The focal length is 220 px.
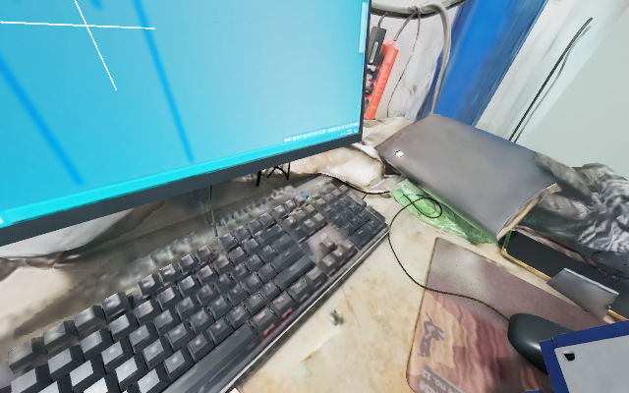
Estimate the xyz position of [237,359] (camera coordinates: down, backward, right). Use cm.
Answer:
(15.2, -20.1, -7.2)

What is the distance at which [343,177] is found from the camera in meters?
0.43

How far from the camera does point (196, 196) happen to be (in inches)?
13.58

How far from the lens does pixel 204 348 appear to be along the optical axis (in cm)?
19.6

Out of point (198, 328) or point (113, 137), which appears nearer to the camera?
point (113, 137)

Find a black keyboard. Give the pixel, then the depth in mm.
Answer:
(128, 343), 194 mm

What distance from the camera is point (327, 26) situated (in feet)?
0.82

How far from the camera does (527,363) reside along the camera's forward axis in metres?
0.23

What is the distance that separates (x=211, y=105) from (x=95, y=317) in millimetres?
224

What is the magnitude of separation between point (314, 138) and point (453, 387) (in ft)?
1.01

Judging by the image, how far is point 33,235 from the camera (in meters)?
0.17

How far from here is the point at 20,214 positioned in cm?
16.5

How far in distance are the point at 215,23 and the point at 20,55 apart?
0.427 feet

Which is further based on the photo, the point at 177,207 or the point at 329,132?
the point at 177,207

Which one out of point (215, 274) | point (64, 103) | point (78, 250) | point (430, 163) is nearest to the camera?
point (64, 103)

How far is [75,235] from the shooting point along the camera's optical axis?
0.26m

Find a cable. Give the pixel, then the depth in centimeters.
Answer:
(394, 12), 53.2 centimeters

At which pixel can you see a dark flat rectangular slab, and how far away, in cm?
(441,163), 41.1 cm

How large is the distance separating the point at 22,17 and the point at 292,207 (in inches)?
10.93

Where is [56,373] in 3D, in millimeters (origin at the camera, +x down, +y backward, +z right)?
(140, -170, -203)
